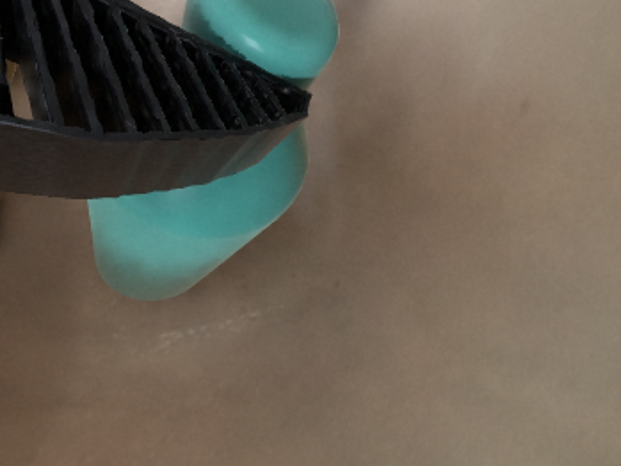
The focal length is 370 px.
what depth is the spot at pixel (274, 123) at
Answer in a sentence. -> From the lens, the spot at pixel (274, 123) is about 6.9 centimetres away.
What's the distance from my viewpoint to the spot at pixel (214, 0)? Answer in a sentence. -> The spot at pixel (214, 0) sits 6.5 centimetres from the camera.
Find the distance between the spot at pixel (296, 52) and the spot at pixel (132, 260). Answer in a sentence. -> As the crow flies, the spot at pixel (296, 52) to the spot at pixel (132, 260) is 12.2 centimetres.
Does the spot at pixel (132, 260) appear closer to the camera than the spot at pixel (134, 187) in this picture? -> no
So how far away from us is the spot at pixel (310, 75) in this picture? Answer in a sentence. -> The distance from the camera to the spot at pixel (310, 75) is 7.6 centimetres.
